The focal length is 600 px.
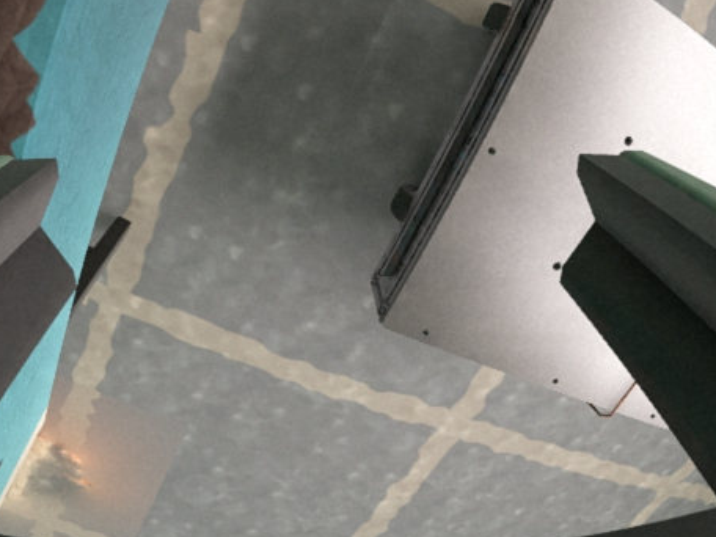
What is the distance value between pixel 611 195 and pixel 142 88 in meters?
1.02

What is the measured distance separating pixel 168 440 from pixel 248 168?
67.8 centimetres

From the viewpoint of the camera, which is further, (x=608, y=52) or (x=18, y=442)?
(x=608, y=52)

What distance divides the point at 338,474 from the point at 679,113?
1.08 metres

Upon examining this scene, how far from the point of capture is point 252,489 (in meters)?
1.39

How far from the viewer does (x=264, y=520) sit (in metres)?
1.45

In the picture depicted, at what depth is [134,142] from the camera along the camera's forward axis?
3.303ft

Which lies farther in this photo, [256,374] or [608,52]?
[256,374]

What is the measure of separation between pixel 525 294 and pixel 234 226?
0.56 m

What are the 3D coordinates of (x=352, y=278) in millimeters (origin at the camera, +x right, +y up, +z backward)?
(-11, -20, -1162)

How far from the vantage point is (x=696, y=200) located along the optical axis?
67 mm

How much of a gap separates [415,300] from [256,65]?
1.630ft

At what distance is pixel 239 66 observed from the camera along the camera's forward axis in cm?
96.9

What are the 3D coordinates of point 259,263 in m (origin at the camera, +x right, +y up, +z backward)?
(-0.186, 0.010, -1.131)

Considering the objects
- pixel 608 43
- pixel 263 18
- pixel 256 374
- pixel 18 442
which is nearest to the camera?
pixel 18 442

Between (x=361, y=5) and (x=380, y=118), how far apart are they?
200mm

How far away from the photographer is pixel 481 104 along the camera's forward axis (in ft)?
2.51

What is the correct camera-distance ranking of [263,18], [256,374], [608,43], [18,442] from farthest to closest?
[256,374]
[263,18]
[608,43]
[18,442]

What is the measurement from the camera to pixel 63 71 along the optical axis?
9.35 inches

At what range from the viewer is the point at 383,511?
1.46 metres

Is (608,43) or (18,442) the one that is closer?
(18,442)

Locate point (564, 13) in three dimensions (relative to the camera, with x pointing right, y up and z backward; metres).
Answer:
(0.246, 0.288, -0.628)

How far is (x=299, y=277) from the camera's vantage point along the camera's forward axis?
1151 mm
